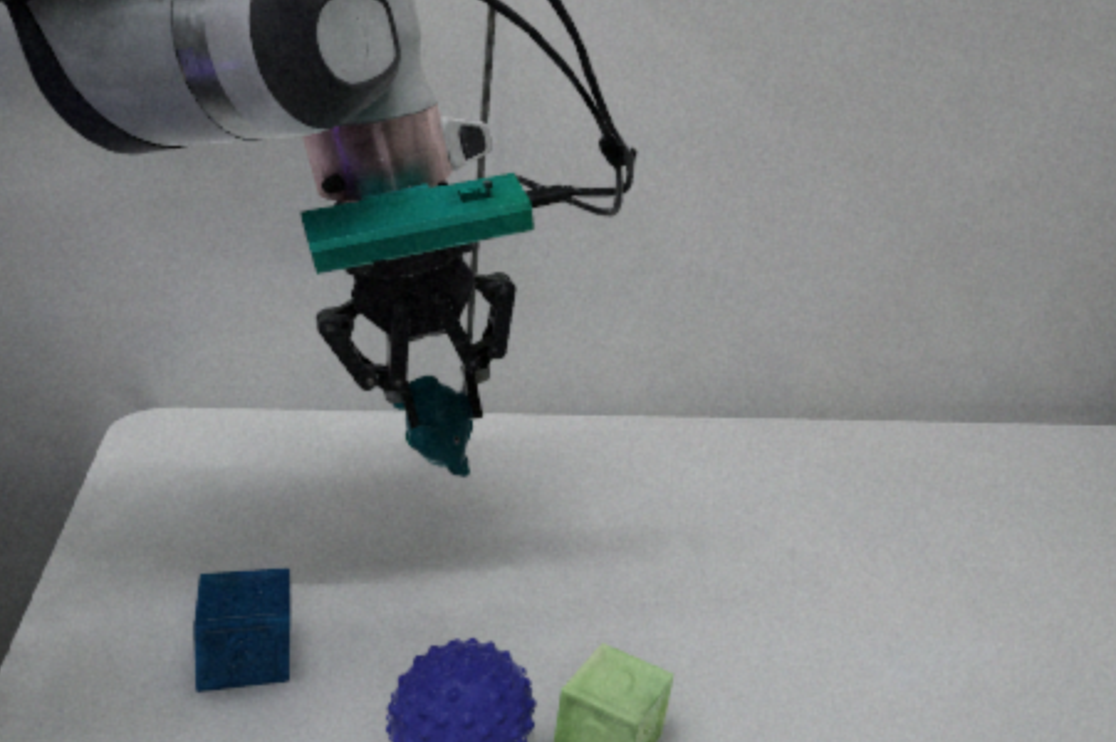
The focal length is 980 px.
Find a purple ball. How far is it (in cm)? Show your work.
Pixel: (461, 691)
Edges: (398, 686), (526, 741)
Size in pixels = √((526 − 398)² + (741 − 686)²) = 139 px
Actual size ≈ 8.0 cm
Depth = focal length × actual size ÷ size in pixels = 980 × 8.0 ÷ 139 = 56.4 cm
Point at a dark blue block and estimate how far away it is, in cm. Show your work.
Pixel: (233, 617)
Edges: (242, 571), (242, 686)
Size in pixels = 686 − 571 = 115 px
Actual size ≈ 7.3 cm
Depth = focal length × actual size ÷ size in pixels = 980 × 7.3 ÷ 115 = 62.2 cm
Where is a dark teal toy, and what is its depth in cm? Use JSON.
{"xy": [434, 434], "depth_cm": 69.7}
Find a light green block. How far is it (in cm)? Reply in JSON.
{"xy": [617, 738], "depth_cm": 59.7}
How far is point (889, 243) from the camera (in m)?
1.074
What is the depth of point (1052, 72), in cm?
103.6
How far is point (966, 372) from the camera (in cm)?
118.9
